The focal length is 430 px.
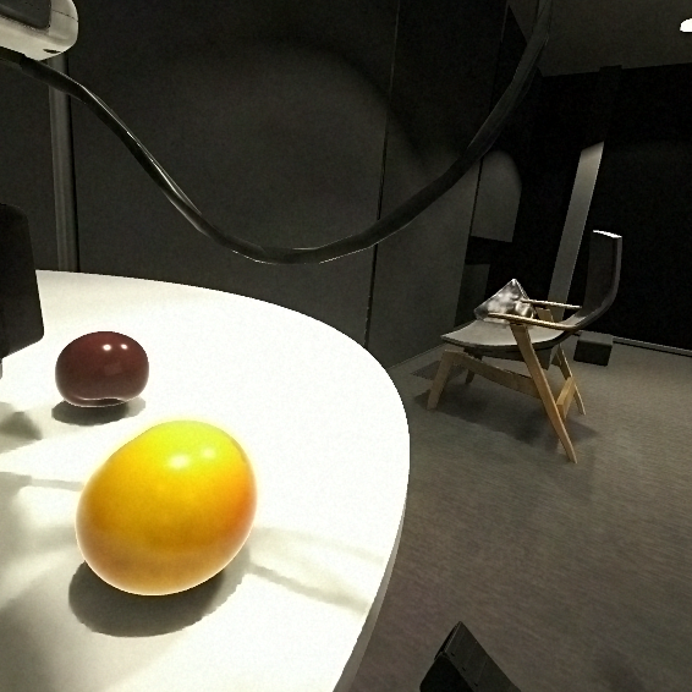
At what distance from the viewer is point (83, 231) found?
3.538 feet

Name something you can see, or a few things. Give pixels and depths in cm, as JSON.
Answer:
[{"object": "purple plum", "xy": [108, 358], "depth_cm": 25.7}, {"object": "orange fruit", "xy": [158, 484], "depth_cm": 13.3}, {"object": "armchair", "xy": [520, 342], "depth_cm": 189.1}]

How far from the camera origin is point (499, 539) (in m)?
1.328

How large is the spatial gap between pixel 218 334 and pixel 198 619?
0.367 meters

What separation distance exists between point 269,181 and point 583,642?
1.642 m

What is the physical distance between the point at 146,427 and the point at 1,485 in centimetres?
7.5

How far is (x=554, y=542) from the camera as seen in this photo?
134.1cm

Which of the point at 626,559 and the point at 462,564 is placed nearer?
the point at 462,564

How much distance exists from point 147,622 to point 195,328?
390 millimetres

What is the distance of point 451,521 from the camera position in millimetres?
1392

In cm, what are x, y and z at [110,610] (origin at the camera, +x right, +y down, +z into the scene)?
(-7.8, 8.8, 14.5)

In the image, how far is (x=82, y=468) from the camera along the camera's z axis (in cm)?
21.8

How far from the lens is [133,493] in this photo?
0.131 m

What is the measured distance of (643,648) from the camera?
1.011 meters

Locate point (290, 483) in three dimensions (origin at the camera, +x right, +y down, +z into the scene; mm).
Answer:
(-29, 71, 223)

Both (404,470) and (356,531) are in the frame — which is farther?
(404,470)

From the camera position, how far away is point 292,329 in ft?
1.766

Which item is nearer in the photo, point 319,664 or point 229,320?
point 319,664
